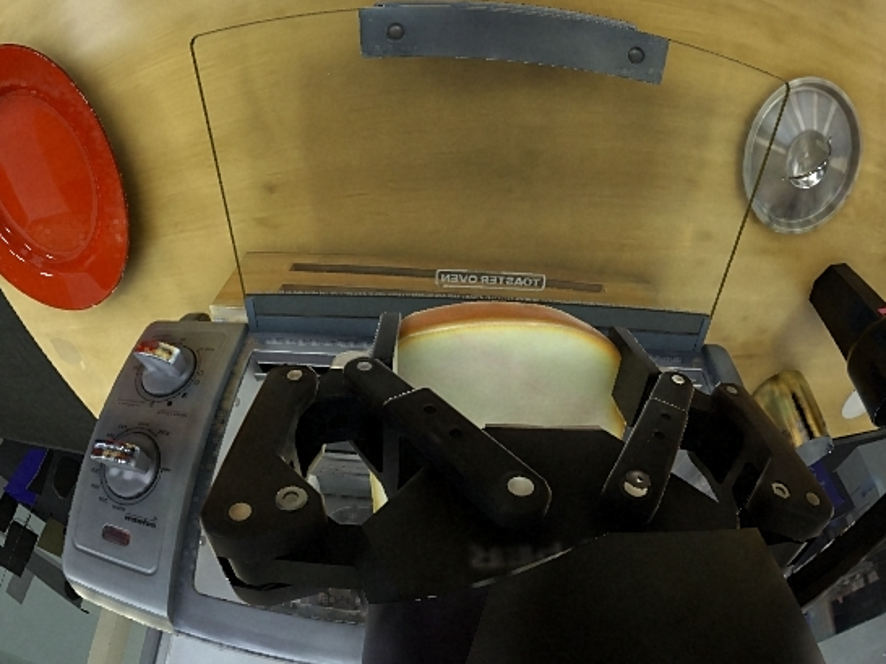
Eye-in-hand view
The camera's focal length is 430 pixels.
Where do I need to move, side to side and up and down, to be pointing at the red plate @ (34, 179), in mm? -> 368 millimetres left / 83 millimetres up
How far does the arm still need to advance before the fingertips are even with the red plate @ (34, 179), in mm? -> 118 millimetres
How far forward along the gripper's pointing direction does the black cup @ (875, 338) sit relative to the gripper's fingertips, in mm? -> 29 millimetres
In the left-right direction, how far is the black cup @ (875, 338) from the fingers, in mm? -> 295 millimetres right
